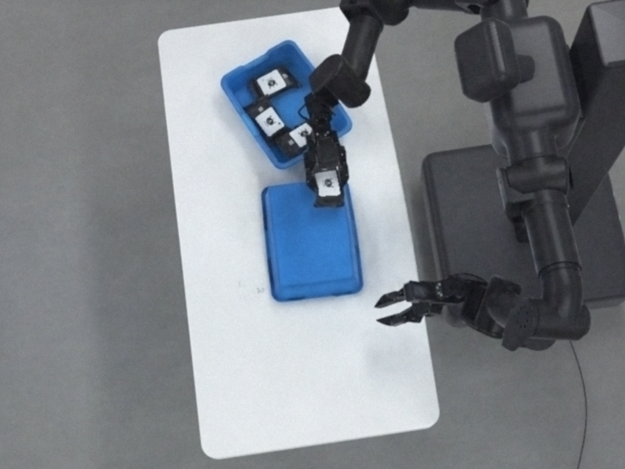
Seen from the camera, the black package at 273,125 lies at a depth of 2.46 metres.
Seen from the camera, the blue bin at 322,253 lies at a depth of 2.31 metres.
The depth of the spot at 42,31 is 3.45 metres.
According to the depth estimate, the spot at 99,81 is 3.39 metres from the camera.
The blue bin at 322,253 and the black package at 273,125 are 0.39 metres apart.
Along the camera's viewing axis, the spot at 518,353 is 3.07 metres out.
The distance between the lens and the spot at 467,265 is 2.91 metres.
